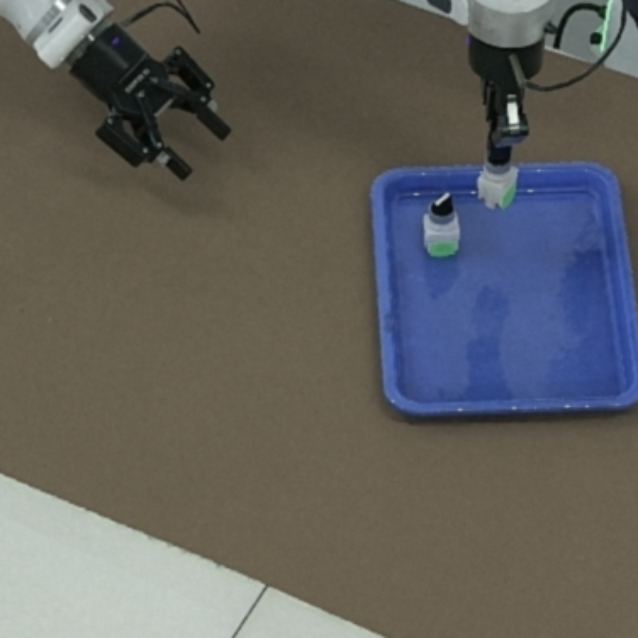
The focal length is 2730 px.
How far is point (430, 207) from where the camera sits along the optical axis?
281.9cm

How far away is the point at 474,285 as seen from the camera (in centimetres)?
282.7

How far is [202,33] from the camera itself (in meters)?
3.09

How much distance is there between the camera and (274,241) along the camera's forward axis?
2876 mm

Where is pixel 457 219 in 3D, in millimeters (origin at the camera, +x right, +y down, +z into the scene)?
(144, -103, 2838)

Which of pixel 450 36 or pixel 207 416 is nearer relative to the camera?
pixel 207 416

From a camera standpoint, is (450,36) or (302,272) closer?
(302,272)

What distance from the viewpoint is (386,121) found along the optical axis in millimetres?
2993

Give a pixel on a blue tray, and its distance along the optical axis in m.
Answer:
[465,352], 2.767 m

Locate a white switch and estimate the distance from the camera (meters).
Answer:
(492, 180), 2.766 meters

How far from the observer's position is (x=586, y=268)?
284.1cm

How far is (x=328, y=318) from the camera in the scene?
2804 mm

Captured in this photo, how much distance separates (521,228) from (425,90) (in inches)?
9.23

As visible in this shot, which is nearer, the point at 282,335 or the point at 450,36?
the point at 282,335

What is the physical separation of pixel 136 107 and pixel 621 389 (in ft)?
1.93

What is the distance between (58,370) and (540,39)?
59.5cm

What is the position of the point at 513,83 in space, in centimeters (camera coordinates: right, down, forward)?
(18.8, -22.7, 263.5)

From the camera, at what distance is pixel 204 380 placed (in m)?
2.75

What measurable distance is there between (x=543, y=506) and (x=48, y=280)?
0.58 m
